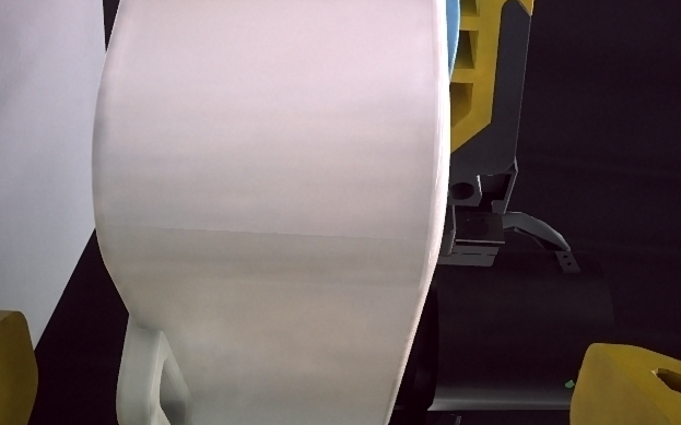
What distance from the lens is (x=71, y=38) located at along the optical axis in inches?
18.19

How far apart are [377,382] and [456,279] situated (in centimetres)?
17.8

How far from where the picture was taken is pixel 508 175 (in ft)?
0.657

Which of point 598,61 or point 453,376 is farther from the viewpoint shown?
point 598,61

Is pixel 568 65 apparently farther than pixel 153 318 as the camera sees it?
Yes

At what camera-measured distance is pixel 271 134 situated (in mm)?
58

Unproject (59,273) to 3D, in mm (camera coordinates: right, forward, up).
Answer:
(-179, 494, -39)

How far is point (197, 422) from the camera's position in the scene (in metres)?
0.100

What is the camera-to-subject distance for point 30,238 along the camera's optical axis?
16.76 inches

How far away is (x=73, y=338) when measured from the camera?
171.3cm

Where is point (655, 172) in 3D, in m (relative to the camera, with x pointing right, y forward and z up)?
(0.617, 1.516, 0.079)

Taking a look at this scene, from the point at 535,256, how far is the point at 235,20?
22.4cm

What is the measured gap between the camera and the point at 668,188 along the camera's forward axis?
1564mm

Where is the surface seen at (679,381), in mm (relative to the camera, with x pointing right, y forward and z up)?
(37, 85, -19)

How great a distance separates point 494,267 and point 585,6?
119.1cm

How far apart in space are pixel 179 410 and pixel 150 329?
0.77 inches

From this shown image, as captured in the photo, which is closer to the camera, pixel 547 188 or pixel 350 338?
pixel 350 338

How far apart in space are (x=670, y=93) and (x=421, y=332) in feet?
4.436

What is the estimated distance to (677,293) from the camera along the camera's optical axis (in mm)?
1684

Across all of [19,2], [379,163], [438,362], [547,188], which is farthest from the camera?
[547,188]

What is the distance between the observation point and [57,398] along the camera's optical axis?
183.0cm

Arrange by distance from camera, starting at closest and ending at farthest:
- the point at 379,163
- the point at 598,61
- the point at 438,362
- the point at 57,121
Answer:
the point at 379,163 < the point at 438,362 < the point at 57,121 < the point at 598,61

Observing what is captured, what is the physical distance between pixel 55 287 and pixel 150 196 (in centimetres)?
46.3
